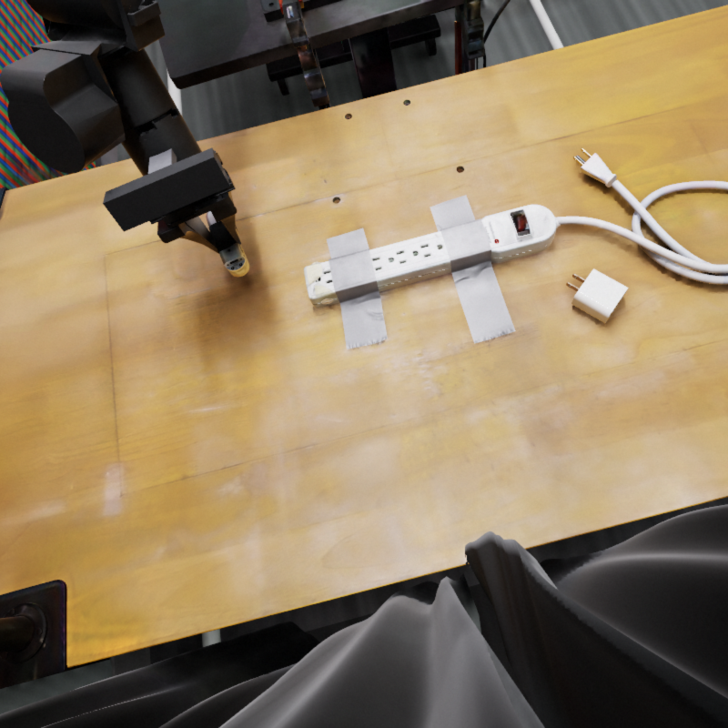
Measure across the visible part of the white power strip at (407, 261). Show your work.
Physical span ≈ 8.5 cm
Endpoints: (374, 271), (447, 251)
Apparent span = √((447 - 374)² + (271 - 251)²) = 76 px
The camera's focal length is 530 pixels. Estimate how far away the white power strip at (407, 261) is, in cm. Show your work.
Depth = focal length · physical span / apparent span = 530 · 8.5 / 76 = 59.3 cm
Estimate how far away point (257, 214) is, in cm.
66.8
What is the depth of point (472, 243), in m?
0.594
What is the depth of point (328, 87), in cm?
173.2
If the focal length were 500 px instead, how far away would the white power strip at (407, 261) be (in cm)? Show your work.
Depth = focal length · physical span / apparent span = 500 · 8.5 / 76 = 55.9 cm
